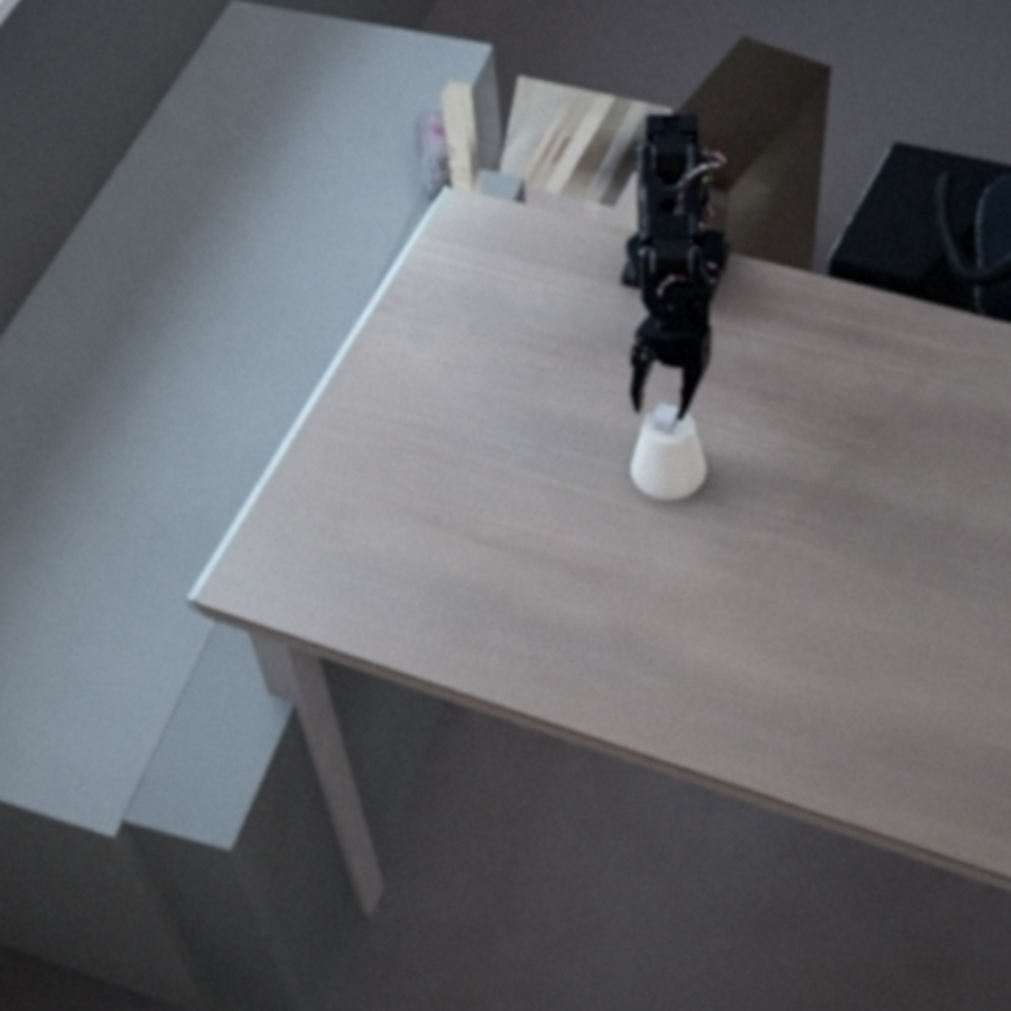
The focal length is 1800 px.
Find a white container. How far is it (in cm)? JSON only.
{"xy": [651, 471], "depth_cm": 173.0}
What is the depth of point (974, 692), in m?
1.589
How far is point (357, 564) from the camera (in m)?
1.732
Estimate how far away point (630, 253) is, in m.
1.916
